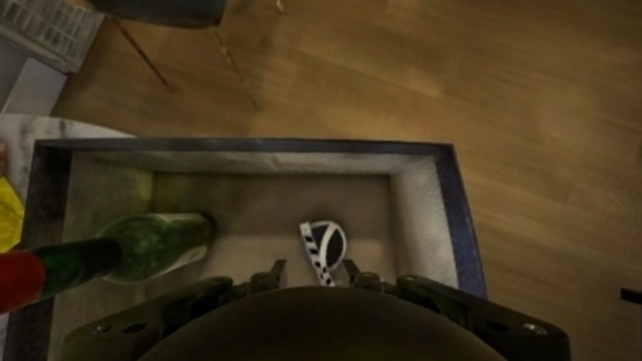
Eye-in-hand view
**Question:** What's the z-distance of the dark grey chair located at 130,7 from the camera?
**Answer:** 57.8 centimetres

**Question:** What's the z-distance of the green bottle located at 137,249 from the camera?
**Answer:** 15.0 centimetres

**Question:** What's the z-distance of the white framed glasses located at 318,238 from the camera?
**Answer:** 25.3 centimetres

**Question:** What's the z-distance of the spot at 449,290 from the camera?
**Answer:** 9.8 centimetres

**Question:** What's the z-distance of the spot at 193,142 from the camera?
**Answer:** 15.4 centimetres

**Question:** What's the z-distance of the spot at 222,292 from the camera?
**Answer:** 10.3 centimetres

